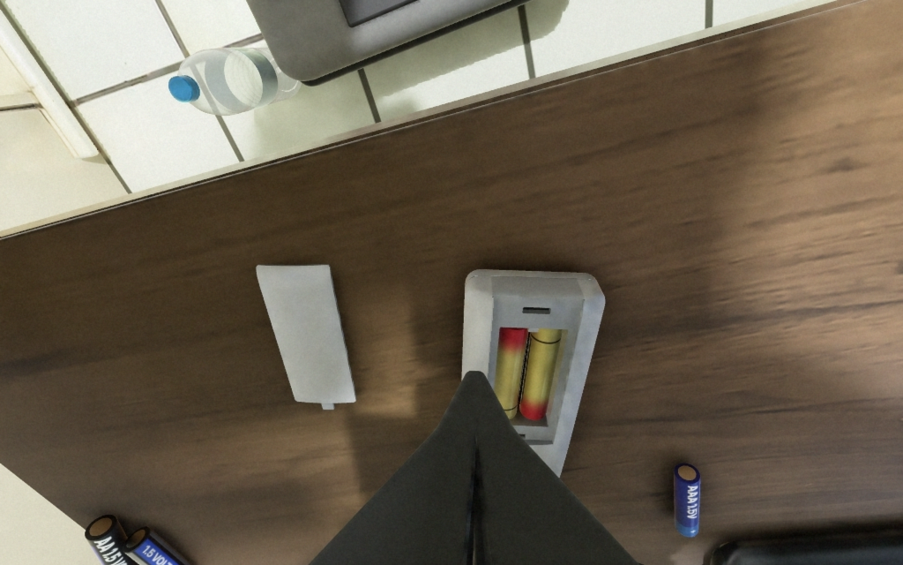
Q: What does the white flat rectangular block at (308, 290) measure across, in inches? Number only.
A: 1.1
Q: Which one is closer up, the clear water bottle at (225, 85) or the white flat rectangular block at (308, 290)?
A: white flat rectangular block
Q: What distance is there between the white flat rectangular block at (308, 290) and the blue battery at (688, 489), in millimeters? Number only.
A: 182
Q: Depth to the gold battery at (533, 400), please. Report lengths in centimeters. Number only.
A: 14.6
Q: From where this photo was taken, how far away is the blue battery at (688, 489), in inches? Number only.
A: 7.0
